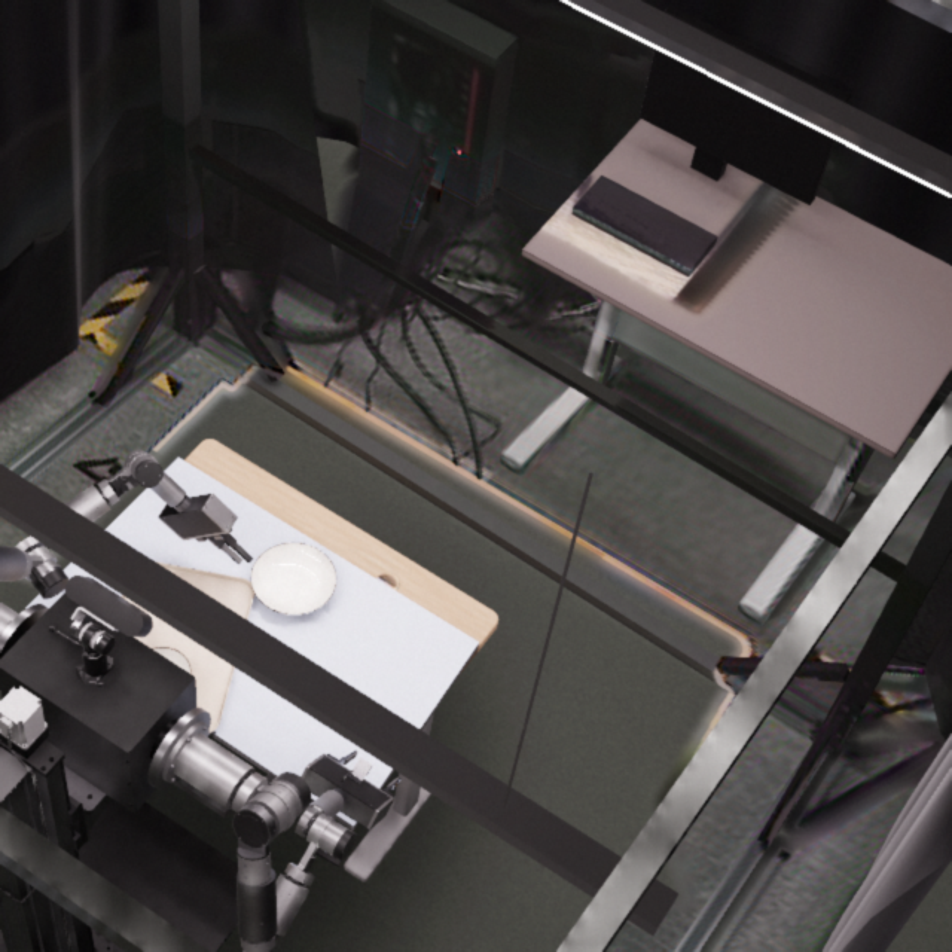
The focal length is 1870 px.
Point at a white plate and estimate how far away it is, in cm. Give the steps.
Location: (280, 579)
Edge pixels: (249, 579), (335, 579)
Size in the image = 335 - 249 = 86 px
Actual size ≈ 17.9 cm
Depth = focal length × actual size / size in the image = 1870 × 17.9 / 86 = 389.2 cm
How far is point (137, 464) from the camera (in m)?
3.674
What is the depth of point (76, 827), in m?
3.298
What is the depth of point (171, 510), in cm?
383.7
